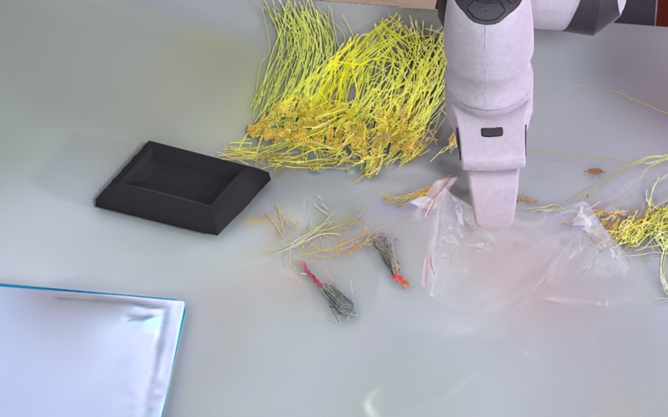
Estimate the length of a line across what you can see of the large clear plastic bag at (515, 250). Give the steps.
Physical size ~ 21.3 cm
Endpoints: (428, 239), (637, 267)
Size in the image = sqrt((637 - 428)**2 + (267 - 239)**2) = 211 px
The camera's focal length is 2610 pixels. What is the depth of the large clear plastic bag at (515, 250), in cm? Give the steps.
Depth = focal length * physical size / size in the image = 2610 * 21.3 / 211 = 263.5 cm
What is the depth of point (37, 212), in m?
2.737
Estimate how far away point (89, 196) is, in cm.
274.8
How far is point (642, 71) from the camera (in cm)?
283.0
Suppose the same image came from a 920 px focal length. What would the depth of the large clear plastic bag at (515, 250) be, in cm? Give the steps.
Depth = focal length * physical size / size in the image = 920 * 21.3 / 211 = 92.9 cm
